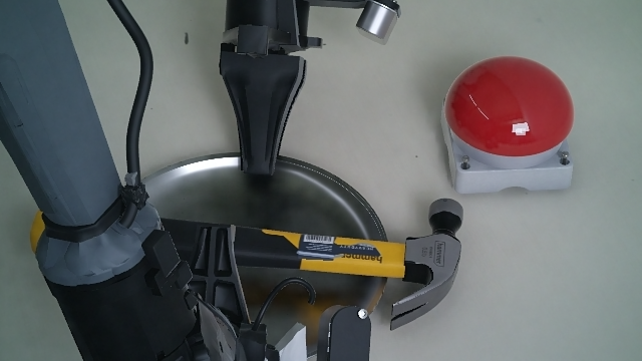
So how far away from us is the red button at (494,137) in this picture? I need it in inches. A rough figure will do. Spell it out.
Forty-two inches.
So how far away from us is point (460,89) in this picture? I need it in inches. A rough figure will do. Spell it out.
Forty-two inches.
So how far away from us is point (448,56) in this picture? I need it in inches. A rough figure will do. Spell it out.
Forty-seven inches.
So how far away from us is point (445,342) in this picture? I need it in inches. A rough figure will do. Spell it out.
Thirty-nine inches.
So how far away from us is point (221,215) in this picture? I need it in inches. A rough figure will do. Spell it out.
Forty-two inches.
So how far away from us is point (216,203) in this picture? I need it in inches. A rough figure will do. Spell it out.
Forty-two inches.
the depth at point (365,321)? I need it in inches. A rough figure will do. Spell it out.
Thirty-three inches.
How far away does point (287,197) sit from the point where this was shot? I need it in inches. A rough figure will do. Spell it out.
Forty-three inches.
